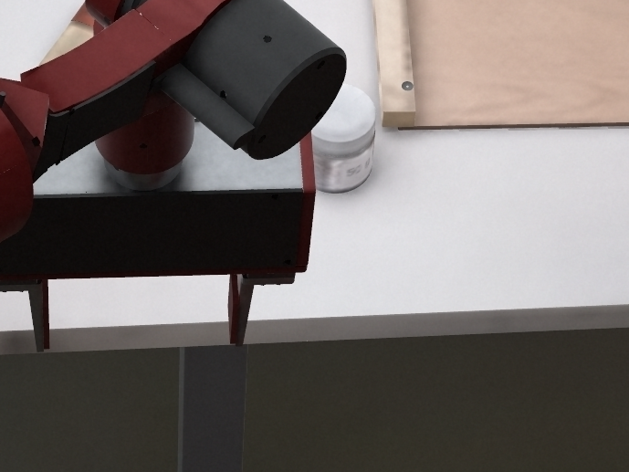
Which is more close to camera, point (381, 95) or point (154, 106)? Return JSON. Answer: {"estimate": "point (154, 106)"}
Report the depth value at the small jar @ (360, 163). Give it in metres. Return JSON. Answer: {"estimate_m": 2.04}
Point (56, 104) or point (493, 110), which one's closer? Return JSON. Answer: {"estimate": "point (56, 104)"}
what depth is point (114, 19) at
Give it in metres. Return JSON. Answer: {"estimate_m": 1.37}
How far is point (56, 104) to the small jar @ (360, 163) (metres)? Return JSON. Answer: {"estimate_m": 0.76}
